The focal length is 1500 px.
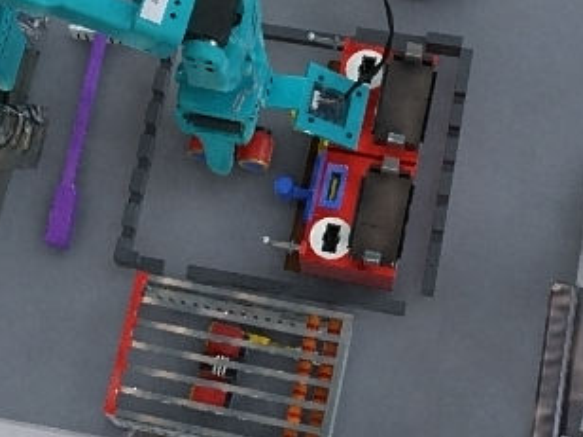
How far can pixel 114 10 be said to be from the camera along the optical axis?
2.649 feet

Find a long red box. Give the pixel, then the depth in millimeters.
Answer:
(381, 188), 959 millimeters

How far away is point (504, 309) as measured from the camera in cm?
97.9

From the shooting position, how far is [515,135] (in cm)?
101.1

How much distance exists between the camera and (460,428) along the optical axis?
0.96 meters

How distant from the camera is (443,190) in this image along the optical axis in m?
0.98

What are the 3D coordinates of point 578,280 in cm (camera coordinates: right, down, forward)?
(18.4, 4.0, 98.4)

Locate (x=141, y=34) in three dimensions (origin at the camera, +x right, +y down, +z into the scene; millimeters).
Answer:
(-81, -100, 809)

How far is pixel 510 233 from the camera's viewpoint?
0.99 metres

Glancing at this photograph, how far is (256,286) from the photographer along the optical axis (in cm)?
97.9

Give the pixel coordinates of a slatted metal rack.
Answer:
[288, 314]

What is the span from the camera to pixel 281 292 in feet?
3.21
